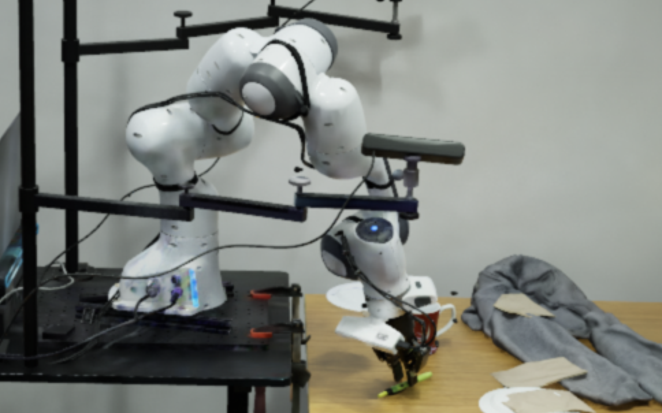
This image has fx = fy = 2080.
the depth at the beige napkin at 523,301?
Options: 7.32 m | 2.49 m | 4.27 m
4.27 m
If I drew a straight line from the spot at 599,275 to the white plate at 487,406, how long would it be?
Options: 0.46 m | 0.82 m | 1.46 m
0.82 m
What's the camera depth reading for the spot at 587,224?
Options: 7.66 m | 4.55 m | 2.70 m | 12.91 m
4.55 m
Are the camera and the spot at 580,234 separated by more than 7 m?
Options: Yes | No
No
Estimate how far the grey sweatpants at 642,364 lies from the beige napkin at 523,301 in the physical scene.
Options: 0.34 m | 1.56 m | 0.73 m | 3.31 m
0.34 m
Range to the grey sweatpants at 642,364?
Options: 16.08 m | 4.02 m | 32.18 m | 8.04 m
4.02 m
Of the white plate at 487,406 and the spot at 599,275, which sits deeper in the scene?
Options: the spot at 599,275 | the white plate at 487,406
the spot at 599,275
